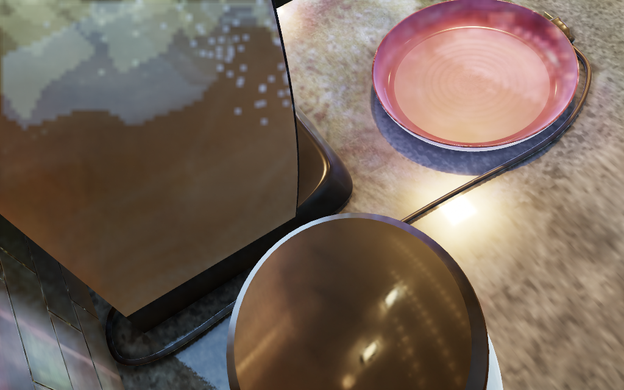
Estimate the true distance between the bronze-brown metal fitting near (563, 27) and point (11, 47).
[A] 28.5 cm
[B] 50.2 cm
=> B
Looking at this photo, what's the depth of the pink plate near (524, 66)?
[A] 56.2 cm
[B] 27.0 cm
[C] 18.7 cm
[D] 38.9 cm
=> A
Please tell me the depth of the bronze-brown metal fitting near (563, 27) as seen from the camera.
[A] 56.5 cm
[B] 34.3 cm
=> A
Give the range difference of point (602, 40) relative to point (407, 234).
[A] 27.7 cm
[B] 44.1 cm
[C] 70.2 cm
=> A
